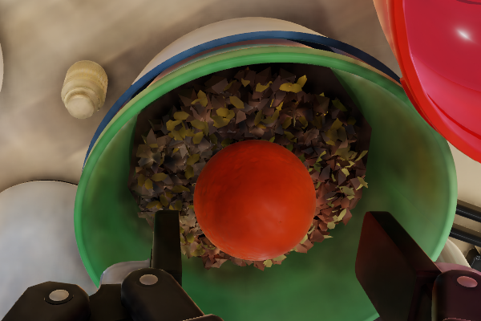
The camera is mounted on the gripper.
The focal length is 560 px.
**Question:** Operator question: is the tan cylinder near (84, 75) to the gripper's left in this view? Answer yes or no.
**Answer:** Yes

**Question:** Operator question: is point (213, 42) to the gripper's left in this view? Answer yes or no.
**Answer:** Yes

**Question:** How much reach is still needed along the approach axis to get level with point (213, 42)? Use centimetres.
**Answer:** 1.3 cm

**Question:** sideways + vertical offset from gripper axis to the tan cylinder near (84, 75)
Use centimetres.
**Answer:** 5.9 cm left, 3.6 cm up

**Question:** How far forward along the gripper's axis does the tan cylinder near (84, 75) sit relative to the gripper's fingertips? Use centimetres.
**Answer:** 5.2 cm

